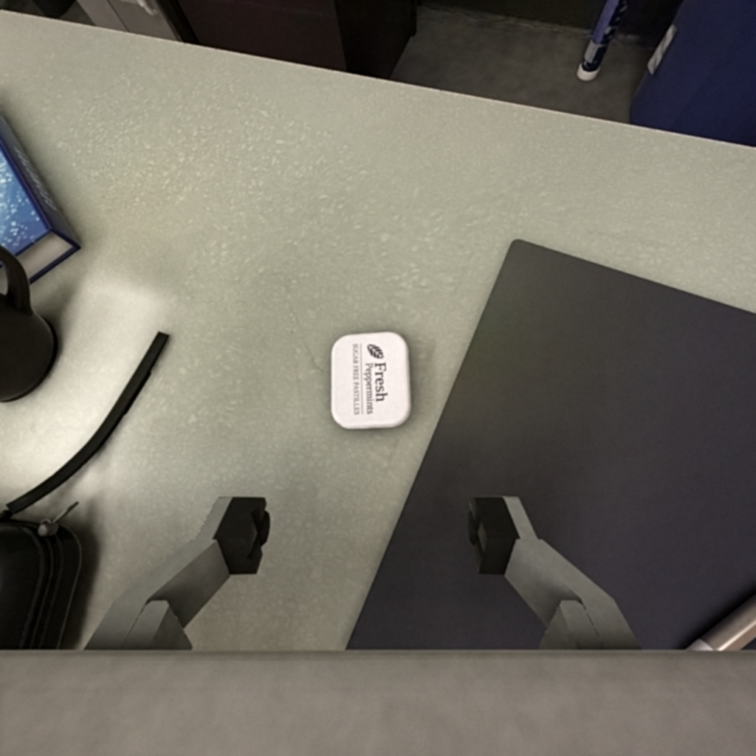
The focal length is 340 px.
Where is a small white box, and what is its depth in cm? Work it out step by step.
Position in the image: (373, 380)
Edge pixels: (368, 333), (372, 427)
Size in the image = √((372 − 368)² + (427 − 333)²) = 94 px
True size ≈ 5.9 cm
Depth = focal length × true size / size in the image = 340 × 5.9 / 94 = 21.3 cm
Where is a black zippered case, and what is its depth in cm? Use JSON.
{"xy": [46, 567], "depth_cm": 18.6}
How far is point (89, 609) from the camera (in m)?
0.21
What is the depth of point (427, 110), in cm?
27.4
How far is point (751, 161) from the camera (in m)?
0.23
